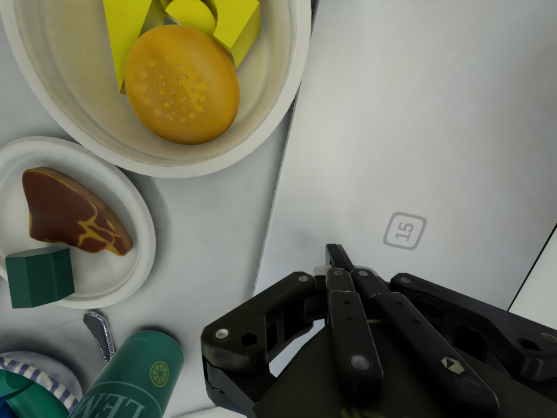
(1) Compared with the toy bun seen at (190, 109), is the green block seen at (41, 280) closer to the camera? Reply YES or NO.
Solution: NO
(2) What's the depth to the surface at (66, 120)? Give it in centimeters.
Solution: It's roughly 13.6 cm from the lens.
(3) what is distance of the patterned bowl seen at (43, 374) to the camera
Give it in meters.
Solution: I'd estimate 0.224 m.
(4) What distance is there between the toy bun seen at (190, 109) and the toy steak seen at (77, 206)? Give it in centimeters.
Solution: Just about 12.9 cm.
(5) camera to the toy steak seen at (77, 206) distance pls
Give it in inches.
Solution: Approximately 7.7 in.
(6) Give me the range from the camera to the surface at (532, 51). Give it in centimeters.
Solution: 16.1 cm or so.
